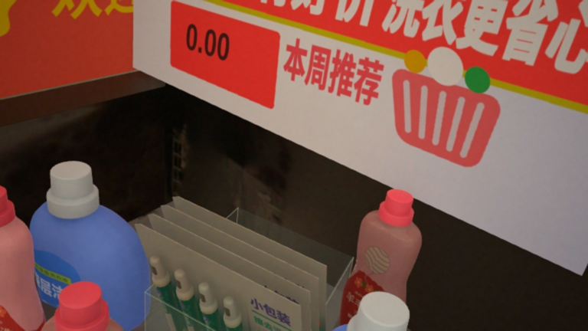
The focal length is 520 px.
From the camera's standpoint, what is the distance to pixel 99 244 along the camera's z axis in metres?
0.54

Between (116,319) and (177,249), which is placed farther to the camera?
(116,319)

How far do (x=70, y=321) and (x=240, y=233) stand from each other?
18.7cm

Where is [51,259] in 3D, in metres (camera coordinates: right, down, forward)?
(-0.255, 0.099, 0.547)

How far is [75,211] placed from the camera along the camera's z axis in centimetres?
54.2

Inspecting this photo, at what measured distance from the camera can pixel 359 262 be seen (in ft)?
1.90

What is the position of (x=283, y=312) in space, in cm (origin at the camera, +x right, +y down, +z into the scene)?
(-0.9, 12.3, 43.6)

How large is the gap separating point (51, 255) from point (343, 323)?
13.26 inches

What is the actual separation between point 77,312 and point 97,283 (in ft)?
0.67

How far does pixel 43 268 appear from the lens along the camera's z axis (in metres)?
0.56

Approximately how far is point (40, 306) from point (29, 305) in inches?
0.61

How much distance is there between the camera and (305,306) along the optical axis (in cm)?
45.0

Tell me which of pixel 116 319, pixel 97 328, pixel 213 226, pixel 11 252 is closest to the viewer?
pixel 97 328

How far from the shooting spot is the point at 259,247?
50.4 centimetres

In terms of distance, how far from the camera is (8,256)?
45.8cm

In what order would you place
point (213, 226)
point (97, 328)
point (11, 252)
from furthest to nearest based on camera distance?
point (213, 226) → point (11, 252) → point (97, 328)

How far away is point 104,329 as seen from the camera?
0.37m

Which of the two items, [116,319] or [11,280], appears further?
[116,319]

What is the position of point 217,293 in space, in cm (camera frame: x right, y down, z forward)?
(-7.2, 11.9, 48.4)

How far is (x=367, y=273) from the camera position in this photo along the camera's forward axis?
57.4 centimetres

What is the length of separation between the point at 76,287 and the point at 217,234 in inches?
5.99

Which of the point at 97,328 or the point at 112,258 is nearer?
the point at 97,328
